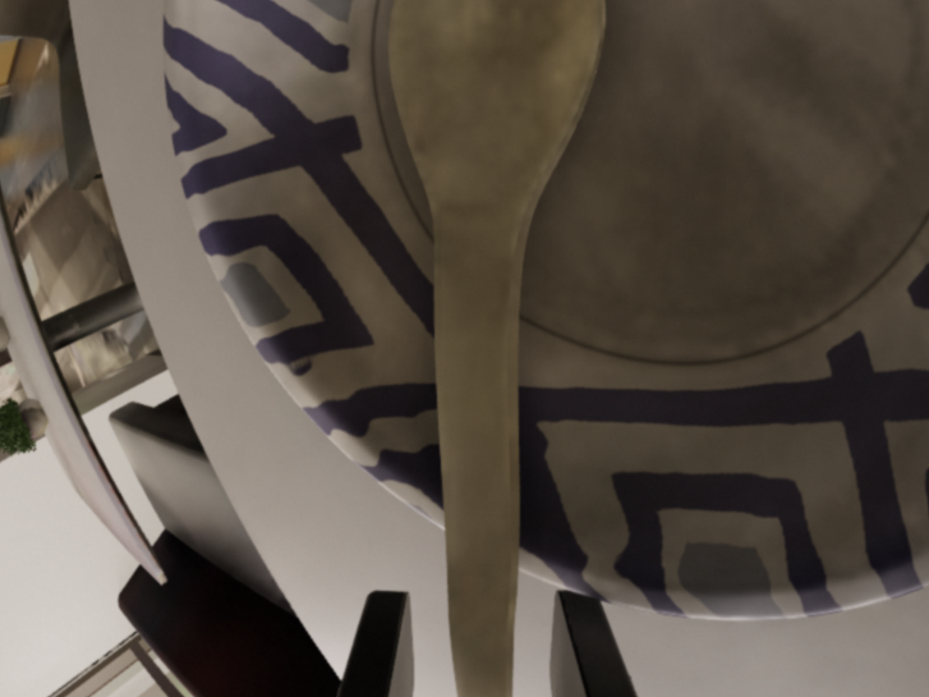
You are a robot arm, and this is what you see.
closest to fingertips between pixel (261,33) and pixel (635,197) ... pixel (635,197)
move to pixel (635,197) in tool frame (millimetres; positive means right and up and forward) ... [23, 73, 6]
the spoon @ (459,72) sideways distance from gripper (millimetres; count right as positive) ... -4
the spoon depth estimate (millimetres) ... 79
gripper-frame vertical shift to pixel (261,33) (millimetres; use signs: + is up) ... 104
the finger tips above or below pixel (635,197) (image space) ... below
